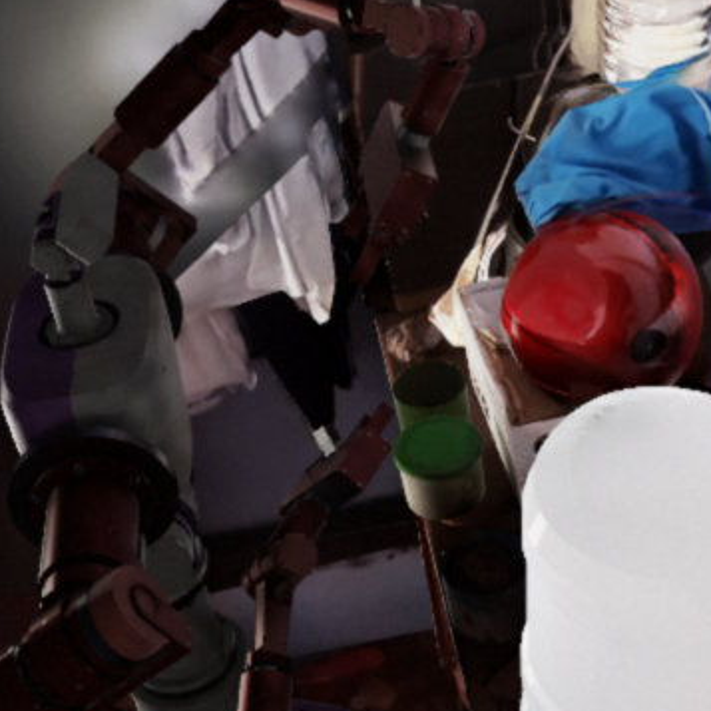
Query: How far is the upturned water jar at 632,580 from me, looking through this camera? (Unit: metres) Roughly is fine.
Result: Around 1.2m.
Query: If you measured straight from the white clothes at 283,243 to the upturned water jar at 632,580 with a ruler, what would you get? (Unit: metres) Roughly is fine.
Result: That's roughly 1.3m.
Query: How far back from the lens is the white clothes at 283,243? (Unit: metres) Roughly is fine.
Result: It's 2.4m away.
Query: Could you check which is nearer to the camera, the surface at 572,224 or the surface at 114,419?
Result: The surface at 114,419 is closer to the camera.
Query: How far is the surface at 255,281 from me, looking through this camera? (Unit: metres) Roughly is fine.
Result: It's roughly 2.5m from the lens.
